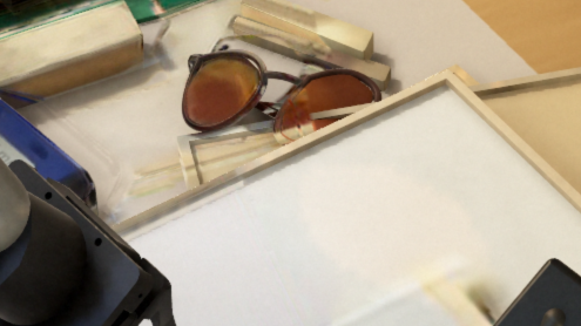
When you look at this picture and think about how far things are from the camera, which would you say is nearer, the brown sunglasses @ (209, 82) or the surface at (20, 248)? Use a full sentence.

Out of the brown sunglasses @ (209, 82) and the surface at (20, 248), closest to the camera is the surface at (20, 248).

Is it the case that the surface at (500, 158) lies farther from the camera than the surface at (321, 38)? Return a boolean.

False

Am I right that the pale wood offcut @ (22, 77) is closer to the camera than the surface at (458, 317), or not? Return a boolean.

False

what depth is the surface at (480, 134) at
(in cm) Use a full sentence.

The range from the camera to the surface at (480, 134) is 113.3 centimetres.

